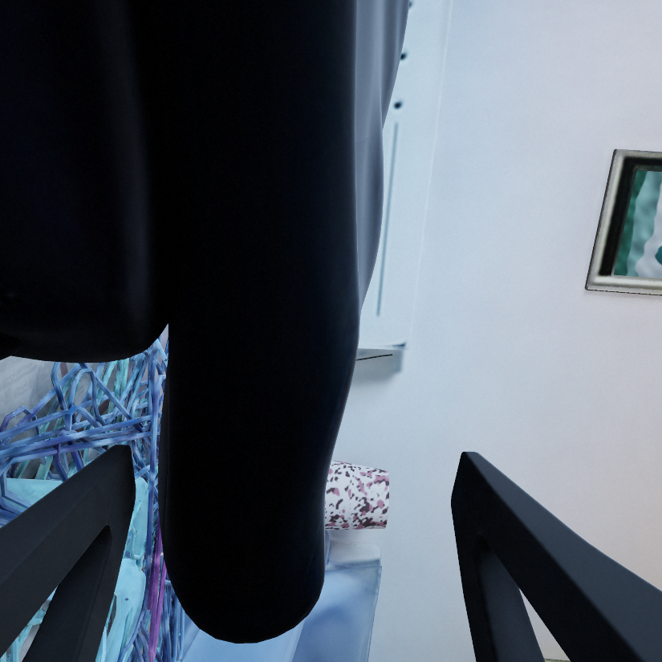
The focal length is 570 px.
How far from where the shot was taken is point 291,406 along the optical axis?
94 millimetres

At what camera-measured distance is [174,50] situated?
0.243 ft

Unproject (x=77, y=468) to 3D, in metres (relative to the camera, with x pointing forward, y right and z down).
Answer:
(0.414, -0.186, 0.100)

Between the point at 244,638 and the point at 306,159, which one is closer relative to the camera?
the point at 306,159

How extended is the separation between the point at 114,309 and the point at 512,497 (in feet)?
0.219

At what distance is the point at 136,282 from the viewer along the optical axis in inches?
3.24

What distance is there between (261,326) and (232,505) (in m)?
0.035

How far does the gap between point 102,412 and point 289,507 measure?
1.587 feet

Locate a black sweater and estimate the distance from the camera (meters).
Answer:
[248, 252], 0.085 meters

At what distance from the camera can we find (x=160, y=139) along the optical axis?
8.2 centimetres

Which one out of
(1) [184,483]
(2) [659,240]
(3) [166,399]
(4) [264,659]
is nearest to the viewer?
(1) [184,483]

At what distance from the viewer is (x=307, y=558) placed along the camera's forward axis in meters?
0.115

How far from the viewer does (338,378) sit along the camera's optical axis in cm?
9.8

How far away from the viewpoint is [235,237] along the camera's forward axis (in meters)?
0.084

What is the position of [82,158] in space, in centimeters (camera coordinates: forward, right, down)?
(6.4, -2.9, -2.0)

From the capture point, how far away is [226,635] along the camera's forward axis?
0.113m

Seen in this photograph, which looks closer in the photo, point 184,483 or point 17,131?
point 17,131
